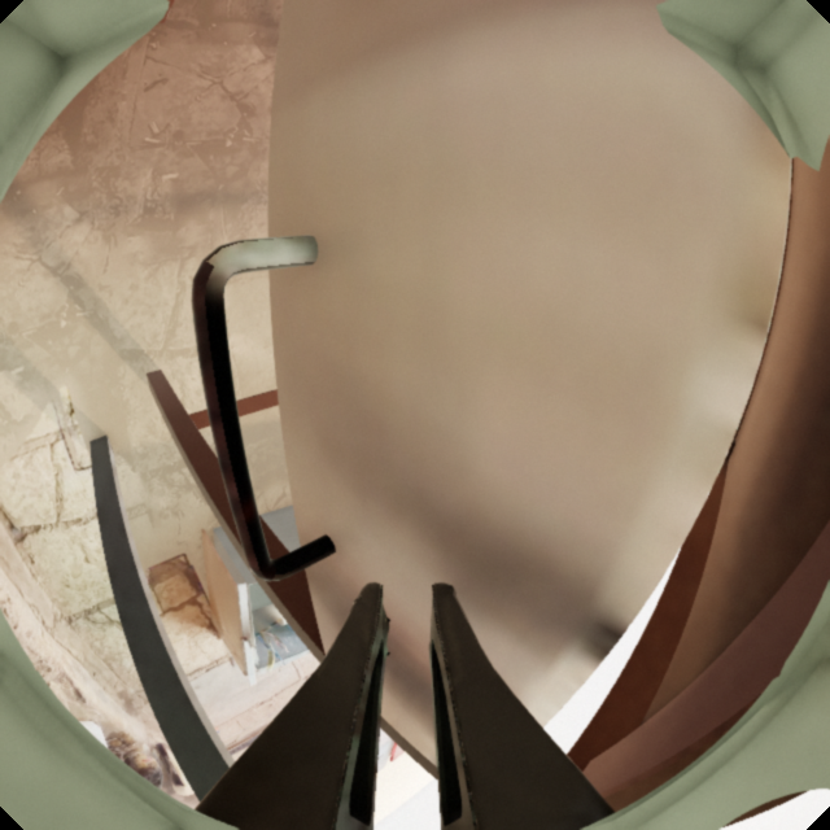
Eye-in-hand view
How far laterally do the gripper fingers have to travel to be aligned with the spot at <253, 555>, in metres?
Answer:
0.051 metres left
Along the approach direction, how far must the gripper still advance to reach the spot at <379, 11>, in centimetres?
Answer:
approx. 2.6 centimetres
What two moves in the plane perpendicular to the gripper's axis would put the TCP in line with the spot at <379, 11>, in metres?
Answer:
0.006 metres left and 0.142 metres up
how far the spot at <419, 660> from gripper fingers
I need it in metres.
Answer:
approx. 0.050 metres
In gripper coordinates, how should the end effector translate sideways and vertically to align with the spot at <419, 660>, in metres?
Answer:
0.004 metres right and 0.049 metres down
